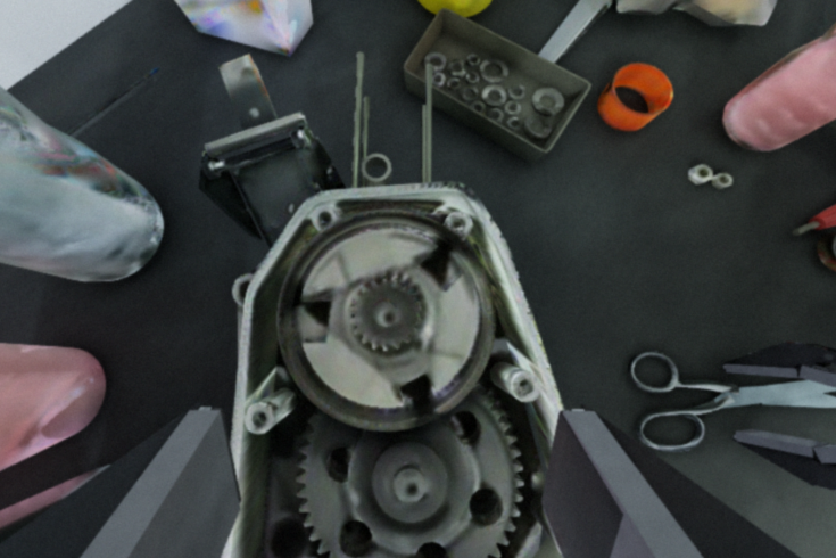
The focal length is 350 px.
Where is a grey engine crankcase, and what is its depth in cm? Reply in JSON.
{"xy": [345, 435], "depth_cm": 14.6}
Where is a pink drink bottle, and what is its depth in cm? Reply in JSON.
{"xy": [832, 70], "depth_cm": 24.1}
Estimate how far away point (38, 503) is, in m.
0.18
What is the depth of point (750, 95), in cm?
28.7
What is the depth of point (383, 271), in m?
0.14
